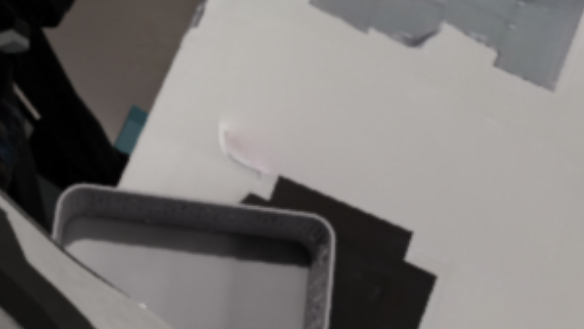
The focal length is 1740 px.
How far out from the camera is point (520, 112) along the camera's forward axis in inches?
45.85

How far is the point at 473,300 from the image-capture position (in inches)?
44.22

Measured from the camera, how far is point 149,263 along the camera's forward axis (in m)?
1.093

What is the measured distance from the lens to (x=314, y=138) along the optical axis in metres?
1.136

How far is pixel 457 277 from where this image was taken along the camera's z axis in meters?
1.126

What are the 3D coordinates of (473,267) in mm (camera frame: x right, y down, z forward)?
(117, 66, 1129)

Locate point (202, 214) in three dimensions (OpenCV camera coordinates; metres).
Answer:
(-0.055, 0.031, 1.076)

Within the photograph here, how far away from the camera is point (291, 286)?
110.3 cm

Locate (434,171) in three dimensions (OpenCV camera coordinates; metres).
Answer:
(0.093, 0.004, 1.143)

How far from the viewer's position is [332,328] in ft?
3.618

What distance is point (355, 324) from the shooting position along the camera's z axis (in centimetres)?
110.6

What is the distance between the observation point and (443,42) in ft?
3.838
